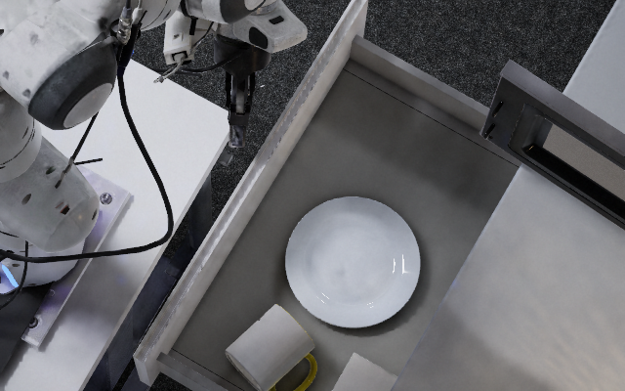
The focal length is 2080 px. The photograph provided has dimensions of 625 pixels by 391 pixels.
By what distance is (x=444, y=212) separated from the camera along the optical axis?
2946mm

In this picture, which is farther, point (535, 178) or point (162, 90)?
point (162, 90)

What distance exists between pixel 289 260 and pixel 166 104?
28.1 centimetres

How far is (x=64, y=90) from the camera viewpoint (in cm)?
217.4

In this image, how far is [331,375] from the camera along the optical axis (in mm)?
2877

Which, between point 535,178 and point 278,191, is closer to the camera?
point 535,178

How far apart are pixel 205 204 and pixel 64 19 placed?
1.023 m

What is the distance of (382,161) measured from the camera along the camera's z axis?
2964 millimetres

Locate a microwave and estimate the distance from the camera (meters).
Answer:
(595, 145), 2.530 meters

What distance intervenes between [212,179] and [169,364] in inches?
35.79

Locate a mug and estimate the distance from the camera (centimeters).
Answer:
(282,342), 280.8 centimeters

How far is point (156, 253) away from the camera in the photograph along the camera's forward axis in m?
2.867

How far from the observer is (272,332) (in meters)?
2.810

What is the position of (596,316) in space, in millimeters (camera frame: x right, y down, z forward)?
(370, 157, 2708)

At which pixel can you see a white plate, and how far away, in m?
[363,275], 2.913 m

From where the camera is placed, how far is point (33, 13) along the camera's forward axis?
2190 mm

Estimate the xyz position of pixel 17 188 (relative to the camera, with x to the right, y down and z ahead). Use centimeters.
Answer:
(-35.1, -0.9, 246.9)

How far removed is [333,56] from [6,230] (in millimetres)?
562

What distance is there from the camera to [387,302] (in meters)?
2.894

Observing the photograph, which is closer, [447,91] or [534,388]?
[534,388]
